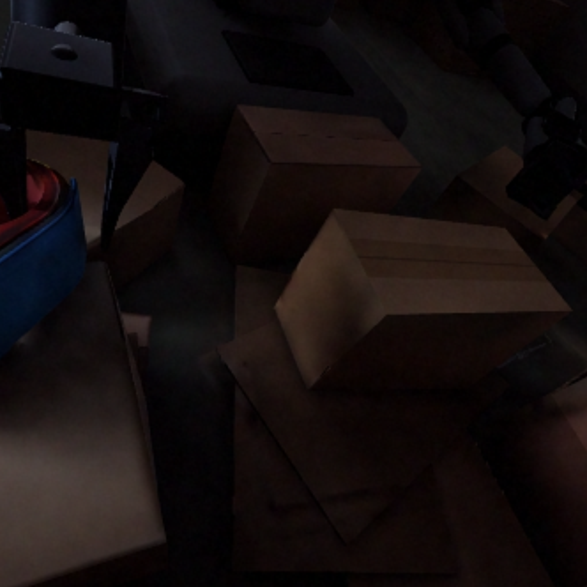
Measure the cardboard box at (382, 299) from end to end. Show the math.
Physical span ~ 32.9 cm
Edge pixels: (277, 299), (563, 299)
Span in the image = 563 - 277 = 286 px
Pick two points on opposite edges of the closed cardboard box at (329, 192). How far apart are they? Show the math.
Physical span ~ 29.1 cm
Edge pixels: (214, 181), (399, 199)
Span in the image = sqrt((399 - 214)**2 + (199 - 181)**2) = 186 px
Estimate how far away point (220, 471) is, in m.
0.492
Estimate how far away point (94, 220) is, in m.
0.488
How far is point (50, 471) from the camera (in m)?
0.224
